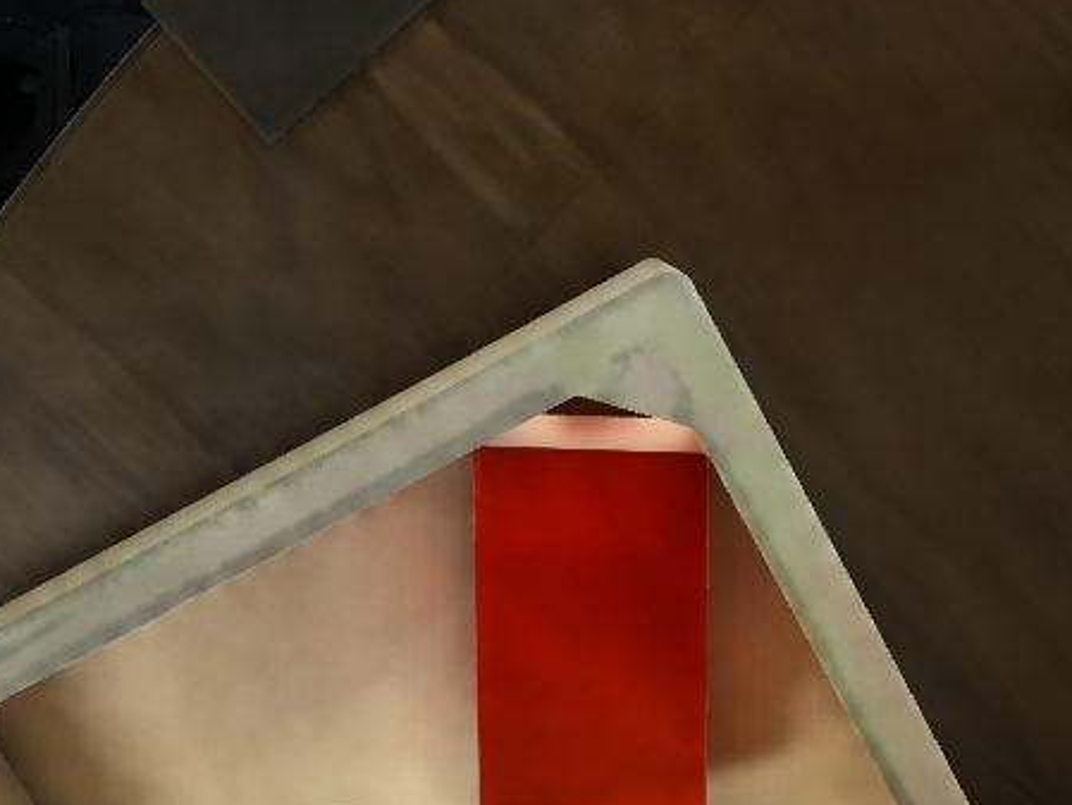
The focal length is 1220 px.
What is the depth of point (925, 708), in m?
0.19
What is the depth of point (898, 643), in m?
0.19
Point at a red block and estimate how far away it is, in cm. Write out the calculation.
Position in the image: (555, 698)
Edges: (475, 647), (706, 647)
Span in the image = 706 - 475 = 231 px
Physical span ≈ 2.9 cm
Depth = focal length · physical span / span in the image = 1220 · 2.9 / 231 = 15.3 cm
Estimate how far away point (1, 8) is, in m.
1.19
